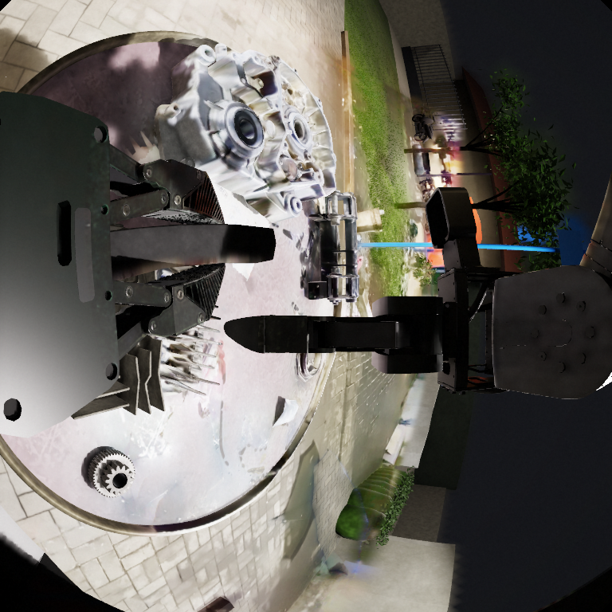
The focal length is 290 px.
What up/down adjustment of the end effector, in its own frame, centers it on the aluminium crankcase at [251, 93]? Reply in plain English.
The up/down offset of the aluminium crankcase at [251, 93] from the tool axis, in the gripper's frame, is 15.4 cm up.

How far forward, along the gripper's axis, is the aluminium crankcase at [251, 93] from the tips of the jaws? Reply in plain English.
The forward offset of the aluminium crankcase from the gripper's fingertips along the approach axis is 6.6 cm.

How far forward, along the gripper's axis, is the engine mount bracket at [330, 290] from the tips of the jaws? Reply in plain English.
The forward offset of the engine mount bracket from the gripper's fingertips along the approach axis is 29.8 cm.

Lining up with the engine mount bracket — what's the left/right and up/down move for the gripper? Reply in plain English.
Pointing the fingers straight at the engine mount bracket calls for a shift of 5.8 cm to the right and 7.8 cm down.

